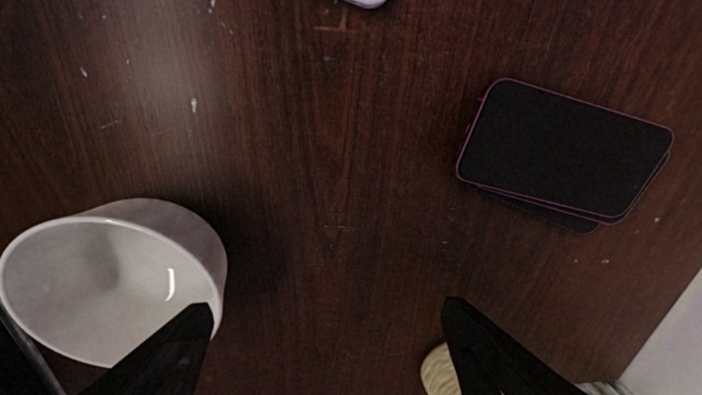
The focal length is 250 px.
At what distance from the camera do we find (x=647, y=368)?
0.403 meters

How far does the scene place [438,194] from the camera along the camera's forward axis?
219mm

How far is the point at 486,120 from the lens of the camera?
173 mm

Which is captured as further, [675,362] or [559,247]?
[675,362]

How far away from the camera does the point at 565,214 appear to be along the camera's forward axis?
0.772 feet

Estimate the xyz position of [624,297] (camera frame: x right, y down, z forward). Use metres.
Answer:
(0.313, 0.115, 0.319)

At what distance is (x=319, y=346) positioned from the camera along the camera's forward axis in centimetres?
27.7

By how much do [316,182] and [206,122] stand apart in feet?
0.291

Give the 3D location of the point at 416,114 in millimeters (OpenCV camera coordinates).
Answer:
(47, -62, 187)

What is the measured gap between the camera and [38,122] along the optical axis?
0.482ft

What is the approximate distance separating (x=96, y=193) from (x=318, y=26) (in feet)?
0.655

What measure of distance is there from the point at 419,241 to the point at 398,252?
22mm

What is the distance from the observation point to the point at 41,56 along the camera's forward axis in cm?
13.4

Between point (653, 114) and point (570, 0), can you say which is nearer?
point (570, 0)

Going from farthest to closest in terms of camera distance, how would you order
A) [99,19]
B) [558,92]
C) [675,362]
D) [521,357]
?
[675,362] > [558,92] > [99,19] > [521,357]

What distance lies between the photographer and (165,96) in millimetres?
154

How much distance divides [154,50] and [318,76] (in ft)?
0.335
